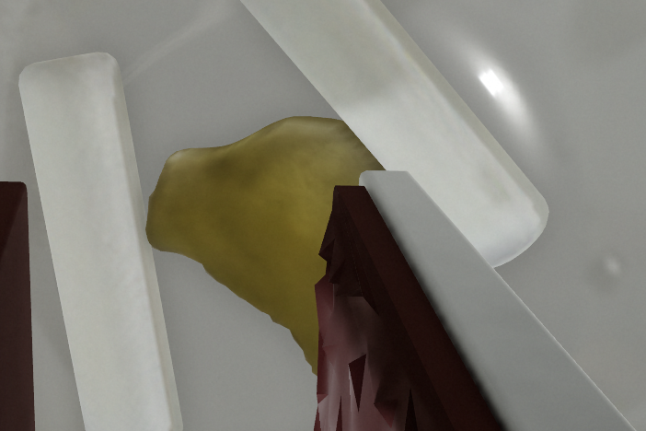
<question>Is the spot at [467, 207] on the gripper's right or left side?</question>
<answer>From what I can see, right.</answer>
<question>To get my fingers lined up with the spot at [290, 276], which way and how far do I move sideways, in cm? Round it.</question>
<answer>Around 1 cm right.</answer>
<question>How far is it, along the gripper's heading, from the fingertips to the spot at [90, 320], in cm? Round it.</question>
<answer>Something like 2 cm.</answer>
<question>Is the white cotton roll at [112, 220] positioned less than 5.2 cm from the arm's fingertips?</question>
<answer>Yes</answer>
